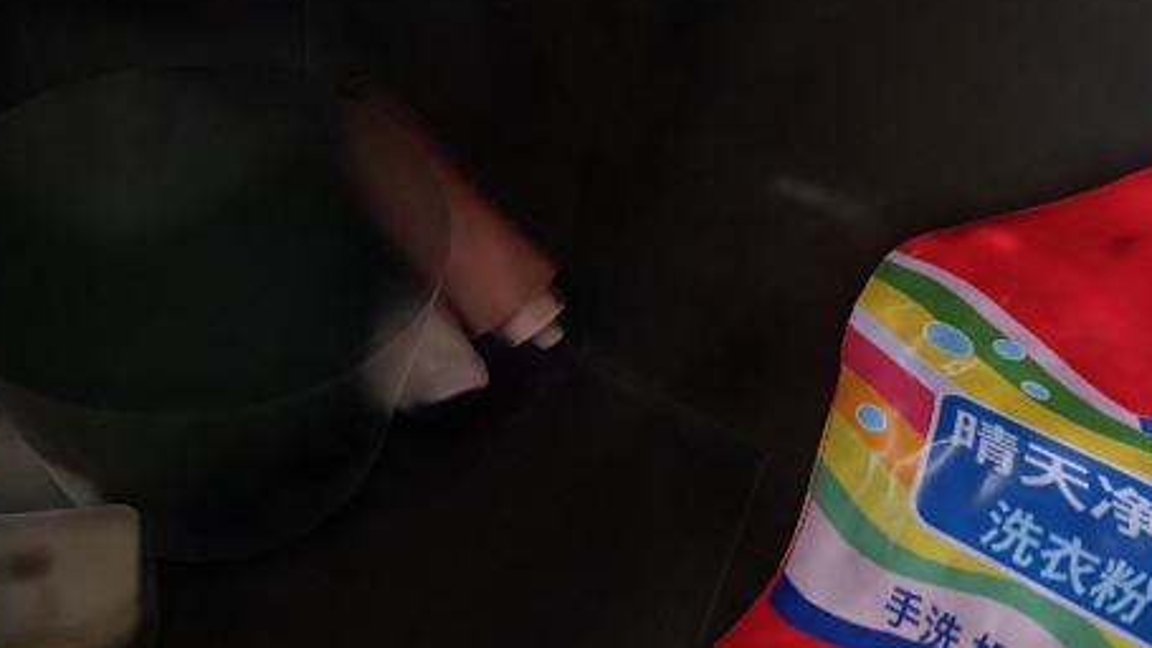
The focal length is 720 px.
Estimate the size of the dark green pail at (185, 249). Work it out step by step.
True size ≈ 24.6 cm
Edges: (58, 89), (367, 478)
Apparent size = √((367 - 58)² + (478 - 89)²) = 497 px
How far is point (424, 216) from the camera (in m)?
0.34
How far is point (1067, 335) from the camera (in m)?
0.34
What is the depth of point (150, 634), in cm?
32.4
